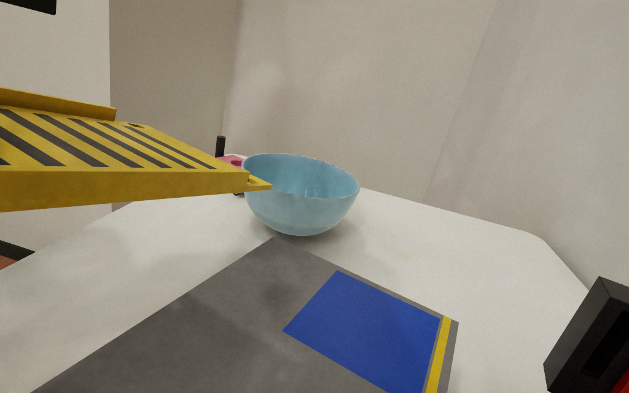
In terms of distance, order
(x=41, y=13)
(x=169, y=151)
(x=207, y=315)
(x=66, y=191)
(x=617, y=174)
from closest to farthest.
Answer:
1. (x=66, y=191)
2. (x=169, y=151)
3. (x=207, y=315)
4. (x=617, y=174)
5. (x=41, y=13)

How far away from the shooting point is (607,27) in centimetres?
59.5

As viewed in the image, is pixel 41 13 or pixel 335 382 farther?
pixel 41 13

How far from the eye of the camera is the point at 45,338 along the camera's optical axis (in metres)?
0.237

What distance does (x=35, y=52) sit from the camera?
1009 millimetres

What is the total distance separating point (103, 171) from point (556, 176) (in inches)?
28.46

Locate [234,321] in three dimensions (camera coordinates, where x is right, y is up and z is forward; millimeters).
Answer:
(-53, -82, 227)

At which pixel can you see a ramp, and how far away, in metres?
(93, 162), 0.117 metres

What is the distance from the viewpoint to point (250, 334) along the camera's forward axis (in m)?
0.220

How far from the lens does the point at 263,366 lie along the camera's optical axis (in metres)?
0.200

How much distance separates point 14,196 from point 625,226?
0.586 metres

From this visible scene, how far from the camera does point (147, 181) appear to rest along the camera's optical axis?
0.107m

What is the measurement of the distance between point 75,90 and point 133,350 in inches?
43.58

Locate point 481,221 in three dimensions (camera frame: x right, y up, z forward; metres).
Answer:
(0.303, -0.045, 0.625)

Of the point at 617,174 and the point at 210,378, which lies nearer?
the point at 210,378

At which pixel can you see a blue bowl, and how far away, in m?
(304, 209), 0.374 m

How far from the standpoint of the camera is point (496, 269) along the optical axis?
465mm

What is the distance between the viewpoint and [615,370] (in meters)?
0.126

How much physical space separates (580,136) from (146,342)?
0.695 meters
